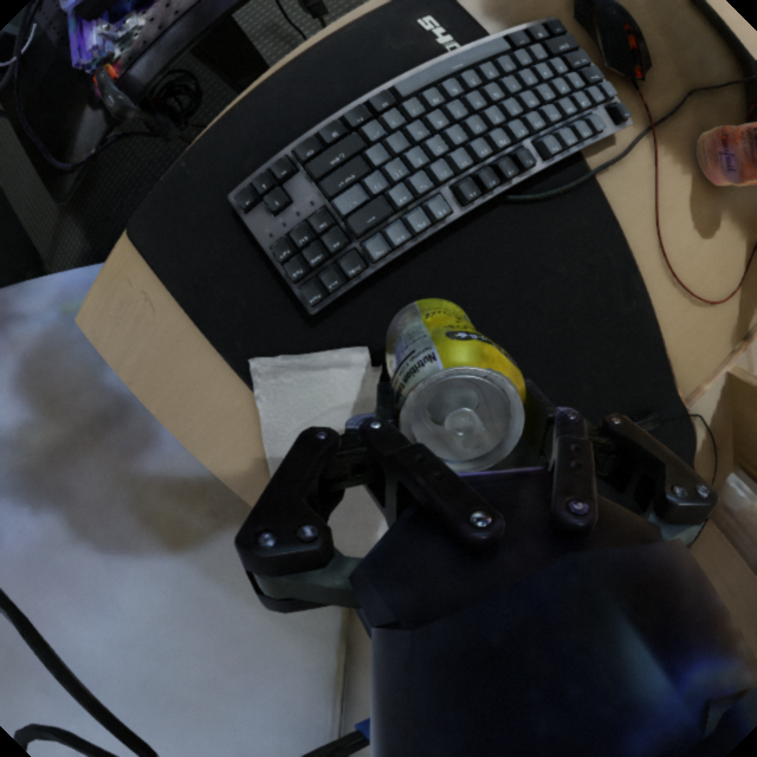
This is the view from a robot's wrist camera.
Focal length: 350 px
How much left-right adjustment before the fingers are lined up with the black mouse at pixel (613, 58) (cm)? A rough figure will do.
Close to 19 cm right.
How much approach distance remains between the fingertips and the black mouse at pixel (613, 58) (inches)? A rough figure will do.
6 in forward.
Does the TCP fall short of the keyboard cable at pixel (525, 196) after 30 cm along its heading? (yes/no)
No.
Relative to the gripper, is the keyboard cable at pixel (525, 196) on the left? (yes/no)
No.
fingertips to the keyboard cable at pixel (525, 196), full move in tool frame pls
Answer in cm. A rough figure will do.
Move 9 cm right, 12 cm up and 15 cm forward.
